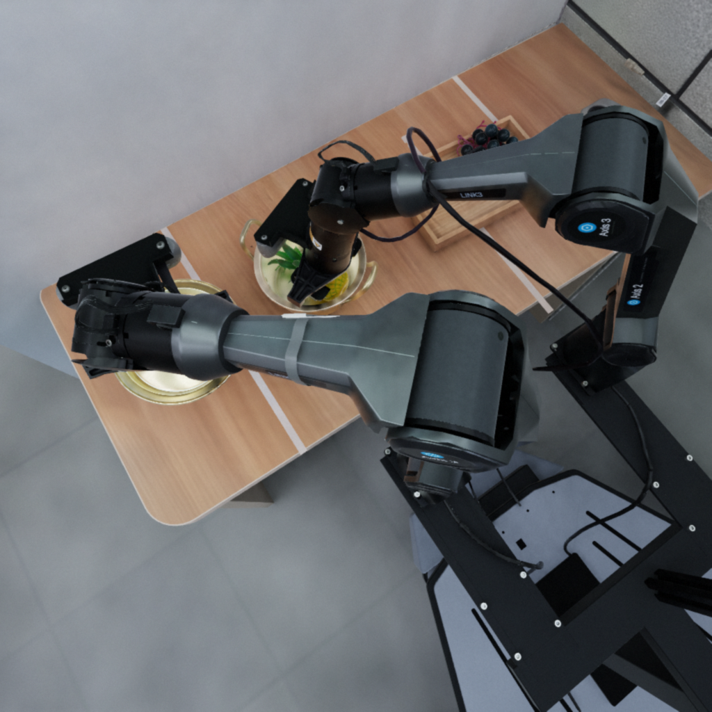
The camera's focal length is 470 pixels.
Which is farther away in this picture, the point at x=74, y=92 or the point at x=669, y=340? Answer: point at x=669, y=340
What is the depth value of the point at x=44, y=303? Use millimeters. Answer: 735
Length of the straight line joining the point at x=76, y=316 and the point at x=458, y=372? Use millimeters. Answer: 237
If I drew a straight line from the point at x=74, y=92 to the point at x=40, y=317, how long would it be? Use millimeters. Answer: 419
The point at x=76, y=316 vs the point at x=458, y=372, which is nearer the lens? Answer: point at x=458, y=372
